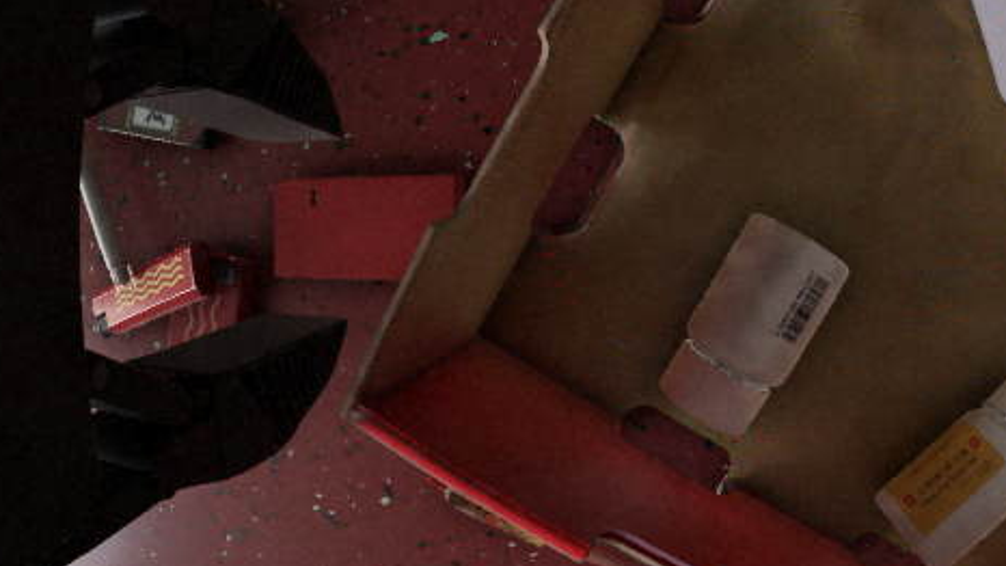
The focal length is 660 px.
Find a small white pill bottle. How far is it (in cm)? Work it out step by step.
Position in the image: (767, 266)
Endpoints: (725, 369), (804, 237)
Size in pixels = sqrt((804 - 725)^2 + (369 - 237)^2) = 154 px
Actual size: about 4.2 cm
Depth = focal length * actual size / size in pixels = 660 * 4.2 / 154 = 18.0 cm
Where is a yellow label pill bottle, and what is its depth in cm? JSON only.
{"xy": [998, 459], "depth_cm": 16.9}
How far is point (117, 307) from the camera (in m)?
0.220
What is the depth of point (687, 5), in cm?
20.3
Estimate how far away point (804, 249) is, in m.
0.170
